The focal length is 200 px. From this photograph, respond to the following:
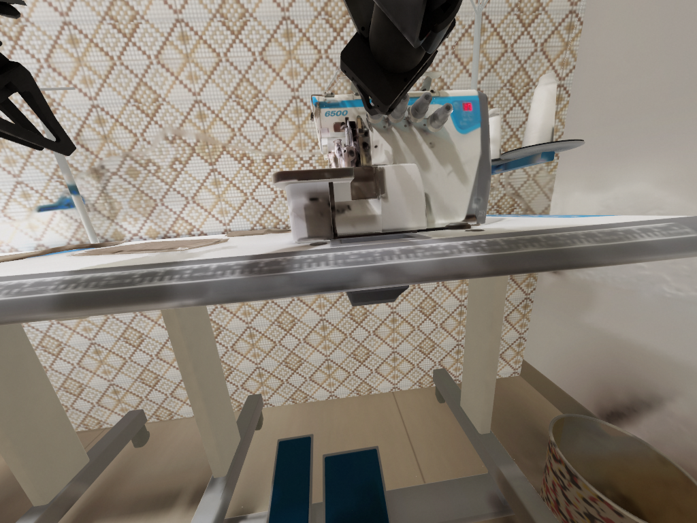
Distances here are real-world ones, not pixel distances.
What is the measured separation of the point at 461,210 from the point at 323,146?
0.895 ft

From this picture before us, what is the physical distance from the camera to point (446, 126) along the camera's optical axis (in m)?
0.336

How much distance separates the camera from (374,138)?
326mm

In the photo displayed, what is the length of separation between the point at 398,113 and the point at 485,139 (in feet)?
0.543

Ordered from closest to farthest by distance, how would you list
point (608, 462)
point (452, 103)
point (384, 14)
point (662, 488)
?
1. point (384, 14)
2. point (452, 103)
3. point (662, 488)
4. point (608, 462)

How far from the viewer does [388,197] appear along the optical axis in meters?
0.321

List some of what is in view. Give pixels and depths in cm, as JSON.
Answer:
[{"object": "white thread cone", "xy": [546, 92], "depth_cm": 38.6}, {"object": "sewing machine component", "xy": [303, 203], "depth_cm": 30.6}, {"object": "taupe fabric panel", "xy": [210, 243], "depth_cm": 38.4}, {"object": "taupe cloth", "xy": [75, 246], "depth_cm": 48.2}]

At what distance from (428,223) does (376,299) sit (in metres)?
0.164

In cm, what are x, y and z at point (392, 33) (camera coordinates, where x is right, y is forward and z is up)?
(3.5, 16.2, 18.2)

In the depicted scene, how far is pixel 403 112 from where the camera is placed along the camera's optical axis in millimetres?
304

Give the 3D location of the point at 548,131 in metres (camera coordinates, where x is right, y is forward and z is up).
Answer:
(0.394, 0.400, 0.256)

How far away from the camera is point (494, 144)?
1.734ft

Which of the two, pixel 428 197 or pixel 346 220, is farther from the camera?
pixel 428 197

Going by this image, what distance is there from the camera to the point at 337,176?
28.1 centimetres

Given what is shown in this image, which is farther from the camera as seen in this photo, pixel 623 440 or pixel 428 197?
pixel 623 440

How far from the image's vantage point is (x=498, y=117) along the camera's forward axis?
1.697ft

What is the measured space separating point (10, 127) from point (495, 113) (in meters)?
0.809

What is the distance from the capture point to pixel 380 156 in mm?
326
